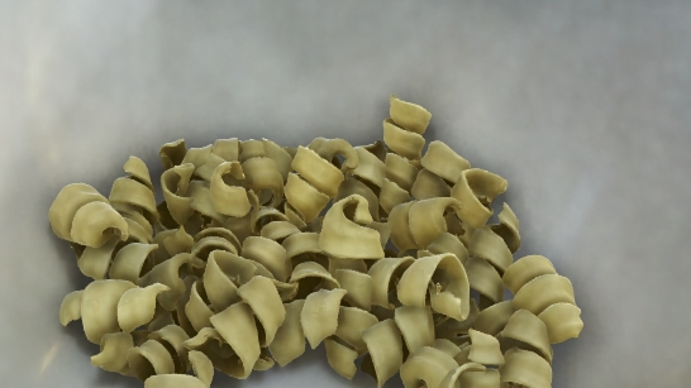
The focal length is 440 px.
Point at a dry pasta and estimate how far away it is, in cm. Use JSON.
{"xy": [409, 293], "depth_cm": 14.0}
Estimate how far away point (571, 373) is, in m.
0.127
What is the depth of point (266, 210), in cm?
16.1
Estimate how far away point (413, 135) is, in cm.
17.2
